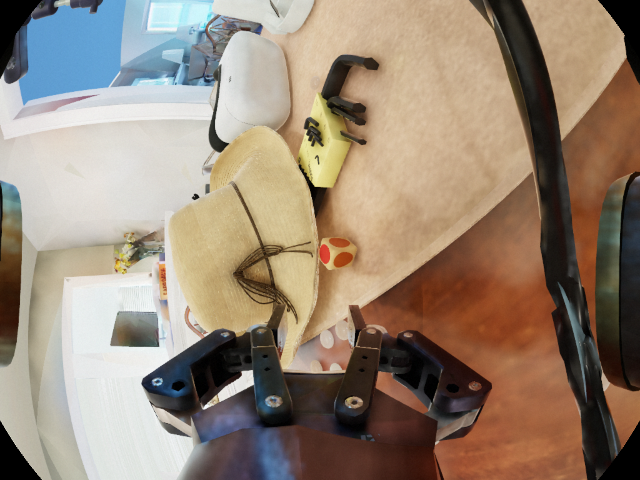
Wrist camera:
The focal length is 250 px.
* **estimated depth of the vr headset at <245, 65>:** 0.246 metres
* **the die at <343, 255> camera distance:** 0.198 metres
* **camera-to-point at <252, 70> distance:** 0.251 metres
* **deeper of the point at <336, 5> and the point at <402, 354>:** the point at <336, 5>
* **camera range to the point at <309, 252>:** 0.228 metres
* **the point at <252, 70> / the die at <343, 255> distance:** 0.245 metres
